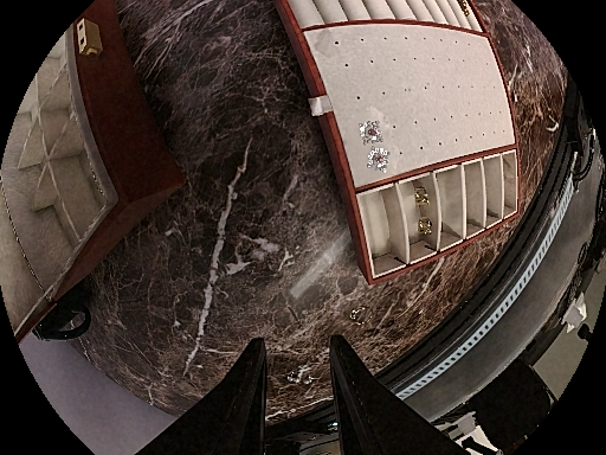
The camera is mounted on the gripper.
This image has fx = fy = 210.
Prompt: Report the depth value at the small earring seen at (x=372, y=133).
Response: 92 millimeters

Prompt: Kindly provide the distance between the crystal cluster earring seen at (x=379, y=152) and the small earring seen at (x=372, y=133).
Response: 10 millimeters

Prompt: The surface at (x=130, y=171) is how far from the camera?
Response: 73 millimeters

